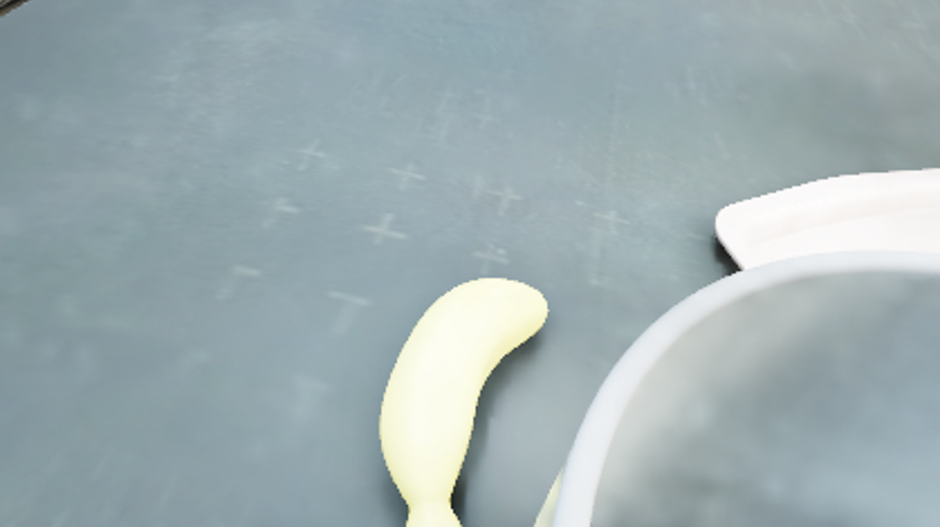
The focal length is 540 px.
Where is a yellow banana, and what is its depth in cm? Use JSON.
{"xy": [416, 402], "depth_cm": 15.4}
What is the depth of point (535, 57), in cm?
33.3
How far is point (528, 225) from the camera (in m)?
0.242
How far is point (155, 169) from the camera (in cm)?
26.4
